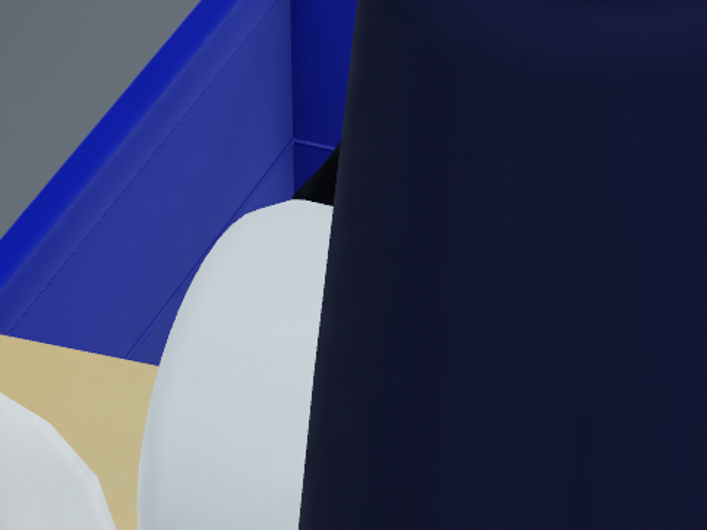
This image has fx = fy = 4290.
Measured from the camera, the point at x=308, y=343 is 729mm away.
Measured from the camera, the point at x=349, y=365 is 400mm away.
The camera sees the point at x=145, y=275 at a depth of 1909mm.
